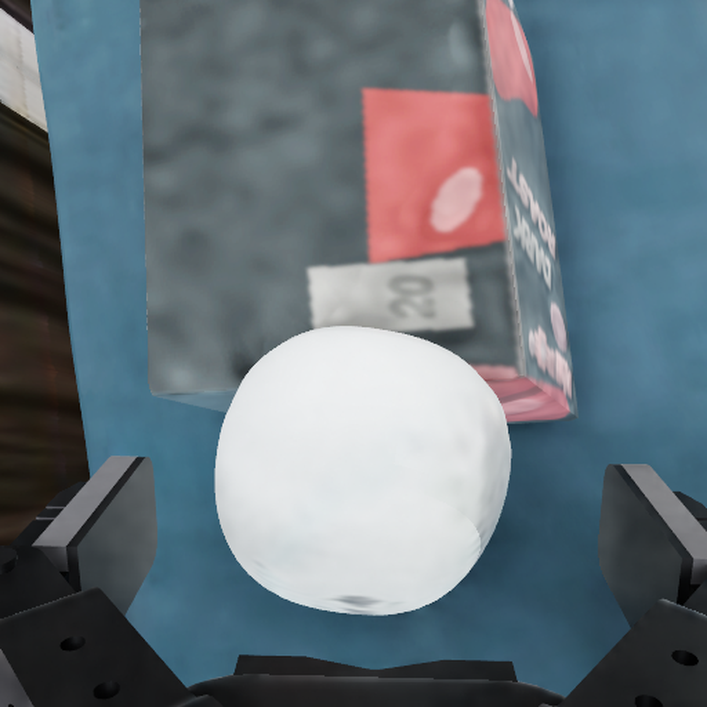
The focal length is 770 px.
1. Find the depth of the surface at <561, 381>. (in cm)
18.8 centimetres.
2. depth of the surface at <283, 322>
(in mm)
163 millimetres.
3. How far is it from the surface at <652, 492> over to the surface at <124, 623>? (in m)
0.087 metres.
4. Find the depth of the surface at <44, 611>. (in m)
0.084 metres.
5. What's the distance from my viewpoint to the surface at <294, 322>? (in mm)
162 millimetres.
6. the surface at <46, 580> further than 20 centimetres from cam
No.
